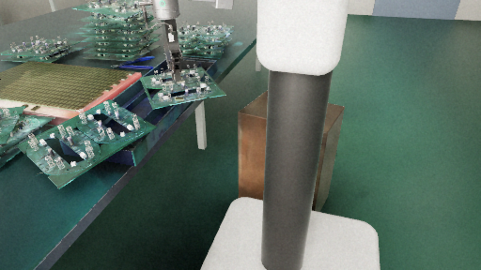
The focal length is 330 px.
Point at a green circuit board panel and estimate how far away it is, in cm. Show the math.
Location: (56, 165)
Endpoints: (38, 166), (128, 110)
Size in pixels = √((128 - 38)² + (166 - 110)²) = 106 px
True size ≈ 19.2 cm
Distance = focal length · true size / size in pixels = 330 · 19.2 / 106 = 59.8 cm
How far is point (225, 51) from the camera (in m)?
1.168
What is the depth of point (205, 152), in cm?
191.7
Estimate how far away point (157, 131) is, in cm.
66.7
